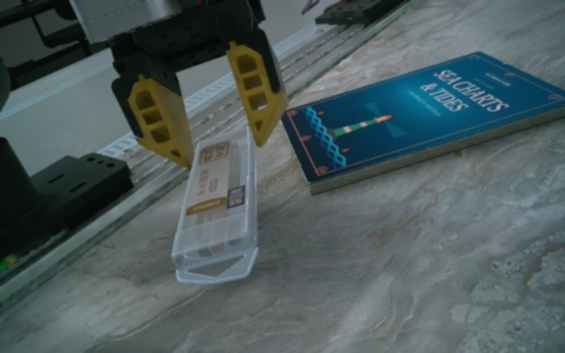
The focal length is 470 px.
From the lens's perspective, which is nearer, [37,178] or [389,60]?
[37,178]

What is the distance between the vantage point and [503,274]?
23.1 cm

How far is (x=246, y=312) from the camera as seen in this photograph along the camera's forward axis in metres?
0.25

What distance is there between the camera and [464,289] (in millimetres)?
229

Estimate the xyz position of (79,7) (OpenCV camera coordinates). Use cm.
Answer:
(-9.3, -7.8, 21.4)

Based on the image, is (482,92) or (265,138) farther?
(482,92)

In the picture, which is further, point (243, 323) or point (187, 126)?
point (187, 126)

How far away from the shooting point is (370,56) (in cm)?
54.2

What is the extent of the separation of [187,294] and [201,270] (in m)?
0.02

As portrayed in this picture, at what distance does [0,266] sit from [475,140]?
1.205ft

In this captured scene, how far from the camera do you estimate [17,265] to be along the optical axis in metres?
0.36

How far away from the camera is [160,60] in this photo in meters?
0.31

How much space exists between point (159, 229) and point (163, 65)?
0.12 metres

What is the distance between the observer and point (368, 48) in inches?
22.34

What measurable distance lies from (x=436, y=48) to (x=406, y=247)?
0.32m

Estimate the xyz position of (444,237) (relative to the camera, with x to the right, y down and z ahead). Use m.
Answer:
(0.091, 0.035, 0.263)

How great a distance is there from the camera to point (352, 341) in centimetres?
22.0
